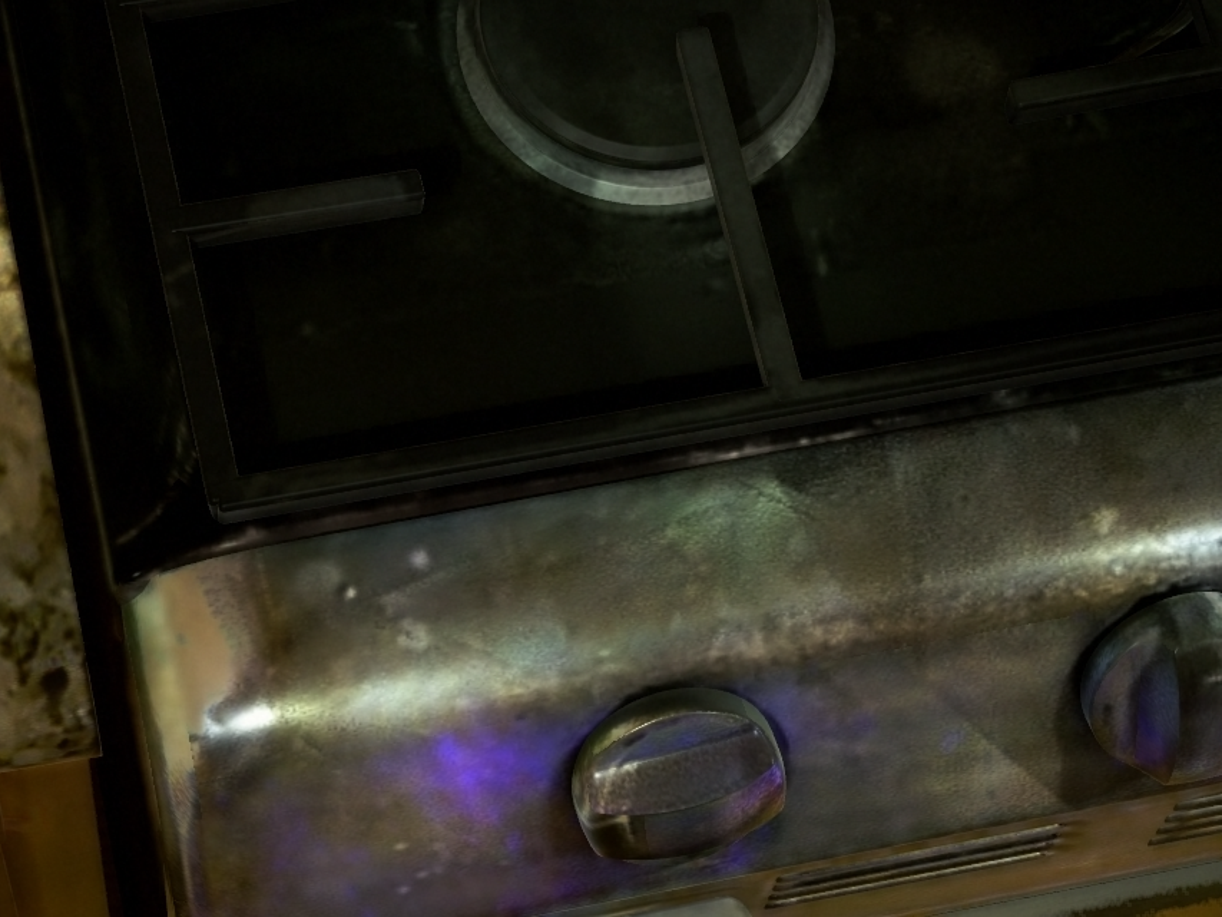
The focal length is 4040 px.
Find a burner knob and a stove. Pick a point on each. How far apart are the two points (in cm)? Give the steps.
Burner knob: pixel (692, 780), depth: about 94.8 cm
Stove: pixel (580, 446), depth: about 95.4 cm
Gap in the image plane: about 8.3 cm
Depth gap = 95.4 - 94.8 = 0.6 cm
Straight-line distance = sqrt(gap in the image plane^2 + depth gap^2) = sqrt(8.3^2 + 0.6^2) = 8.3 cm
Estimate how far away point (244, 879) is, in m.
0.957
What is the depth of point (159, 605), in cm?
95.1
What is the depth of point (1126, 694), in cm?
96.8
